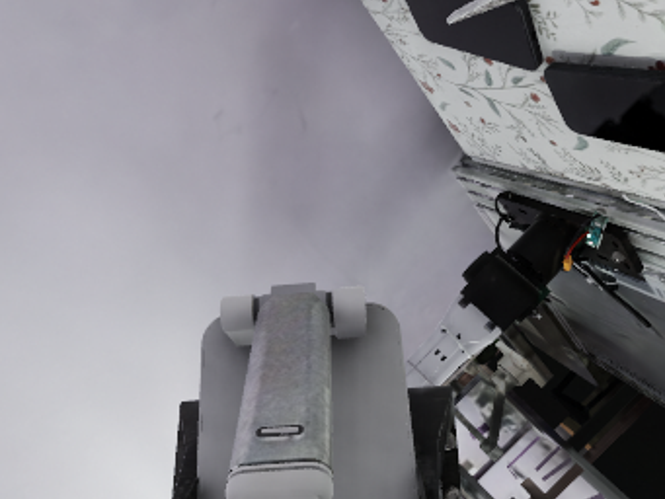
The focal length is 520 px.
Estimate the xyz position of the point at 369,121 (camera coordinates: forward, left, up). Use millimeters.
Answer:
(750, -52, 175)

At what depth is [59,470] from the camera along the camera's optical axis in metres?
0.743

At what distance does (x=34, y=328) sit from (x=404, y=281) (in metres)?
0.540

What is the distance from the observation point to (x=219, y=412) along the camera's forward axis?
0.159m

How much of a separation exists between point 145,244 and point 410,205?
15.41 inches

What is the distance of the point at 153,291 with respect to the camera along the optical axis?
71.4cm

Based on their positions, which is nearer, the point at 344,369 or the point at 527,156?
the point at 344,369

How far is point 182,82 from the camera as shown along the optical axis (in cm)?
65.3

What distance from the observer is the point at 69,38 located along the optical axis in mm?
602

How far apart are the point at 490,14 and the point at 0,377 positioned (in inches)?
27.91

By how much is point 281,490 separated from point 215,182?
2.087 ft

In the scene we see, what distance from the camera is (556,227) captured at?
0.603 m

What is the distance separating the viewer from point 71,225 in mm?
655

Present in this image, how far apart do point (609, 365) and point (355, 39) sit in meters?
0.730

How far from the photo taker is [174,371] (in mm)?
759

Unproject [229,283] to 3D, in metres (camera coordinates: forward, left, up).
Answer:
(0.748, 0.149, -0.052)

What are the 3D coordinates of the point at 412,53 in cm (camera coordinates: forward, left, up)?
(61.6, -9.1, 21.9)

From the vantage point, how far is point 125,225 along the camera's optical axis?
2.221 ft

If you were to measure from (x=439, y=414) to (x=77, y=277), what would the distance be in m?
0.616
